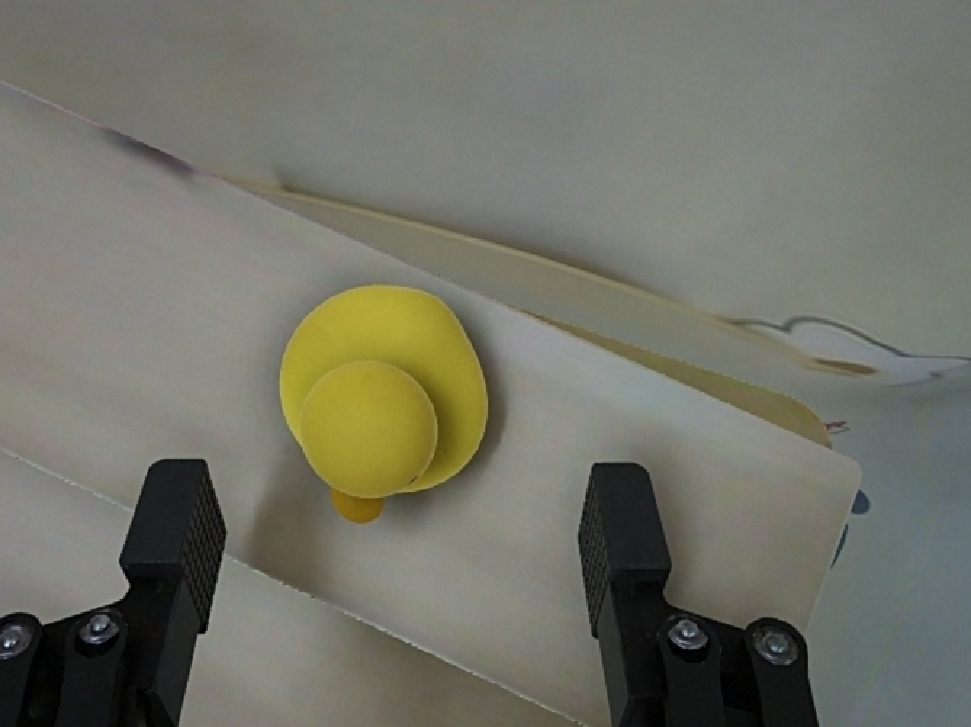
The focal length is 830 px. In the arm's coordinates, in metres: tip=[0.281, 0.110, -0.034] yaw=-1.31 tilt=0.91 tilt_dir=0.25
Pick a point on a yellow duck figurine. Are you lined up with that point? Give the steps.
Yellow duck figurine: pixel (346, 399)
Where the gripper would land if lowered vertically: (404, 516)
Offset right in the image: about -0.007 m
Offset up in the image: about 0.016 m
Image right, in the arm's axes = (cos(yaw), sin(yaw)) = (cos(-1.31), sin(-1.31)) = (0.258, -0.966)
Image up, in the arm's axes = (-sin(yaw), cos(yaw)) = (0.966, 0.258)
Move = offset right * image right + offset up * image up = -0.007 * (0.258, -0.966) + 0.016 * (0.966, 0.258) = (0.014, 0.011) m
Target = tip + move = (0.281, 0.110) + (0.014, 0.011) = (0.295, 0.121) m
Length of the move = sqrt(0.014^2 + 0.011^2) = 0.018 m
Lined up (within 0.02 m)? 0.018 < 0.02, so yes
